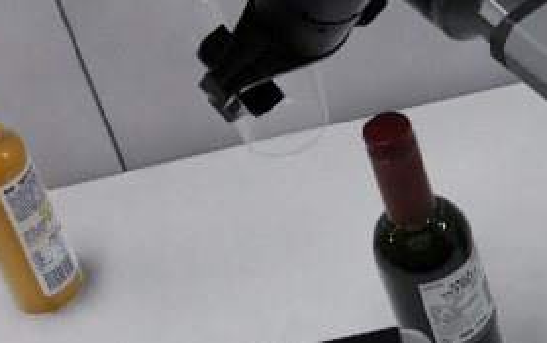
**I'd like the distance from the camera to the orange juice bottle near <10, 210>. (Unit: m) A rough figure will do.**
1.7

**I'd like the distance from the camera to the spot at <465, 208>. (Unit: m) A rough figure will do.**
1.7

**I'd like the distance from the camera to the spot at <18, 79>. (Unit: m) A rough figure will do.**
1.7

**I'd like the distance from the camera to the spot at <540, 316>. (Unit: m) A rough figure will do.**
1.6

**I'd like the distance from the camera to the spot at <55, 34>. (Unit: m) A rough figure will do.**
1.7

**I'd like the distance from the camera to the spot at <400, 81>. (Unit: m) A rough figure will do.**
1.8

